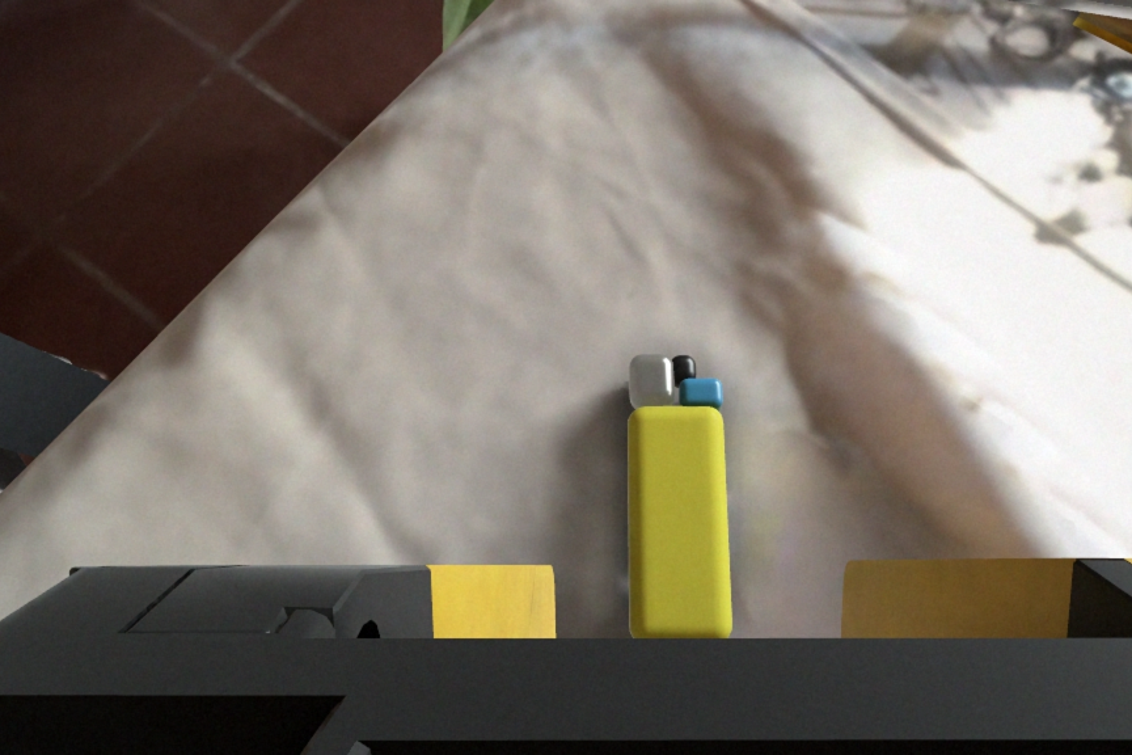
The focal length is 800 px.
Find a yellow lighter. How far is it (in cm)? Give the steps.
Pixel: (681, 486)
Edge pixels: (627, 496), (727, 495)
Apparent size = sqrt((727 - 627)**2 + (496 - 495)**2) = 100 px
Actual size ~ 2.1 cm
Distance = focal length * actual size / apparent size = 800 * 2.1 / 100 = 16.8 cm
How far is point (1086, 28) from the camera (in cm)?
21.3
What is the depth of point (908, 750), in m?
0.031
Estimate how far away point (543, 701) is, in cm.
3.4
